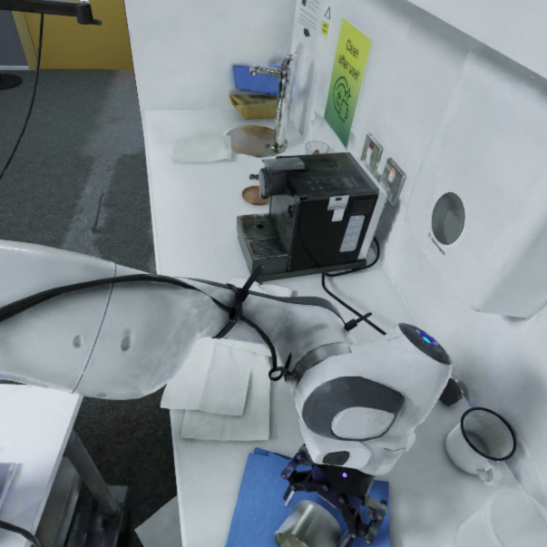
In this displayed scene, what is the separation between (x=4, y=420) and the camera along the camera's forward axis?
857mm

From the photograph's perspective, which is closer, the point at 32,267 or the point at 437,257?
the point at 32,267

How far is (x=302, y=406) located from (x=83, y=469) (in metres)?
0.830

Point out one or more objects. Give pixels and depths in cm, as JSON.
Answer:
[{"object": "white tissue sheet", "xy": [233, 427], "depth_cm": 73.0}, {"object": "white mug", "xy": [491, 442], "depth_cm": 73.9}, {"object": "cup", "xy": [296, 536], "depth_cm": 55.1}, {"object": "yellow tub", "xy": [245, 104], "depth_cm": 164.3}, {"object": "black coffee machine", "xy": [327, 218], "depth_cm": 90.3}]

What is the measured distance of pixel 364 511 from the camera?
2.137 ft

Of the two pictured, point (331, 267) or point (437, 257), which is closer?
point (437, 257)

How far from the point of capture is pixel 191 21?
55.77 inches

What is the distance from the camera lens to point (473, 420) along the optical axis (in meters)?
0.741

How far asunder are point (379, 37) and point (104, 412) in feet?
5.276

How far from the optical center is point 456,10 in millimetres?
348

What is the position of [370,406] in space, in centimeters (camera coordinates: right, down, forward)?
(9.6, 13.2, 40.1)

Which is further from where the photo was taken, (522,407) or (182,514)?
(522,407)

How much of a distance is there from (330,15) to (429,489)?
4.094ft

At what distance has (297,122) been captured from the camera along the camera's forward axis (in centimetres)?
158.3

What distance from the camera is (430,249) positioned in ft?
2.180

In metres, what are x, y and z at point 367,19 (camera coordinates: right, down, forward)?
(0.235, -0.632, 1.014)

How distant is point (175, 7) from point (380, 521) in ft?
5.112

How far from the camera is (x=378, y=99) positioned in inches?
39.69
